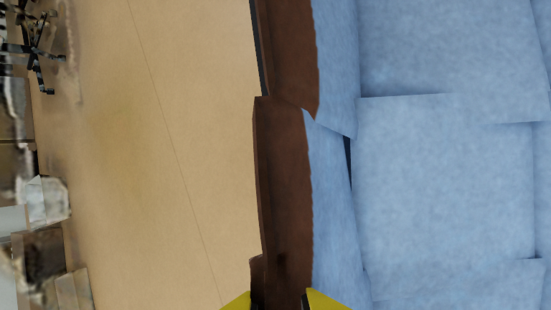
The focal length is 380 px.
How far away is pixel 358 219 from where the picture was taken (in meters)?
0.157

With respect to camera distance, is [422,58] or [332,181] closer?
[332,181]

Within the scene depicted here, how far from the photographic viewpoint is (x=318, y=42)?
13.6cm

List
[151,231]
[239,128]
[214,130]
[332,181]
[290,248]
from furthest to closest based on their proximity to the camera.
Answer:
[151,231] > [214,130] > [239,128] > [332,181] > [290,248]

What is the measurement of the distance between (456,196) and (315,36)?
0.088 metres

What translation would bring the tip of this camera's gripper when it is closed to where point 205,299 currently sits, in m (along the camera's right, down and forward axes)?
(-0.308, 0.583, 1.568)

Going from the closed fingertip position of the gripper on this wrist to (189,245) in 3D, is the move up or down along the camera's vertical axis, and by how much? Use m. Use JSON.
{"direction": "down", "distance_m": 0.361}

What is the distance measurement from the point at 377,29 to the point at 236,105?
131.9cm

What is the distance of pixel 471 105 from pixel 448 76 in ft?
0.049

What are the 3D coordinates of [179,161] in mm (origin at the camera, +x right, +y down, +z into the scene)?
(-438, 31, 1751)

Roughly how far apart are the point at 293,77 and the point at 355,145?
0.152 feet

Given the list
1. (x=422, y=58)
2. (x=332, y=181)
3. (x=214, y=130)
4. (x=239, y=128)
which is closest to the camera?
(x=332, y=181)

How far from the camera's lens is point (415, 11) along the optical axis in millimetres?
164

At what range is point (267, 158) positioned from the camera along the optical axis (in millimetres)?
104

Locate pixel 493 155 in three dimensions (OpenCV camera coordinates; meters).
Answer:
(0.090, 0.000, 0.159)

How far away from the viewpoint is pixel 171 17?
1727mm

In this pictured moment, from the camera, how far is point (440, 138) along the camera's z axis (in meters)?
0.155

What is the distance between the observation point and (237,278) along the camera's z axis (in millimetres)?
1519

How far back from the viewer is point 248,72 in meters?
1.404

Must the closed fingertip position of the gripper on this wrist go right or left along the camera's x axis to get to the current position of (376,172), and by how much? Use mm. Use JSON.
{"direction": "right", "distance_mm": 39}

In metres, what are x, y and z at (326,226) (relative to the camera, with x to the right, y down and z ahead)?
(0.018, 0.025, 0.132)

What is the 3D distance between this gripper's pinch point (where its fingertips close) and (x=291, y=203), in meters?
0.036

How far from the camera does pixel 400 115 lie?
0.500 ft

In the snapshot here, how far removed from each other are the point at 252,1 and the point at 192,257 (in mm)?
1582

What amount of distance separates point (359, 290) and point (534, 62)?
11.6 cm

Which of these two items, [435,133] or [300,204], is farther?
[435,133]

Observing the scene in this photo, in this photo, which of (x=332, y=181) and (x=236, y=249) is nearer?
(x=332, y=181)
